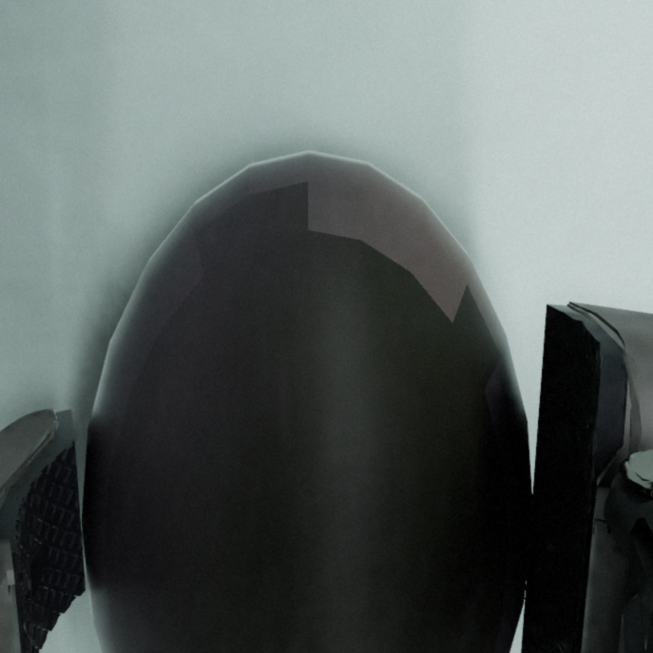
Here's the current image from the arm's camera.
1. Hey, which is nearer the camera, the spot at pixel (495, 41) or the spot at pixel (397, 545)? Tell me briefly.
the spot at pixel (397, 545)
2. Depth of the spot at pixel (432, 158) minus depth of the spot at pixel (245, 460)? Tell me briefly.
That's about 41 millimeters.
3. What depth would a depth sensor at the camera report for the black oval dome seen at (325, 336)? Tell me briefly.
98 millimeters or so.
